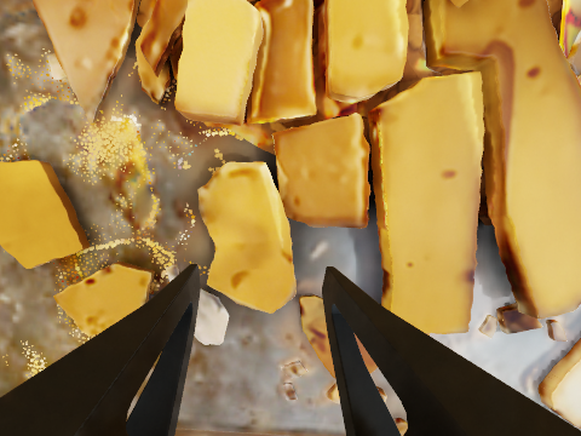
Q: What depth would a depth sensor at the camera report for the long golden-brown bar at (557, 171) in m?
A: 0.144
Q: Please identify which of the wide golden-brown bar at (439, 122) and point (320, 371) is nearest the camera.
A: wide golden-brown bar at (439, 122)
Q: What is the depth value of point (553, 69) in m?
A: 0.133
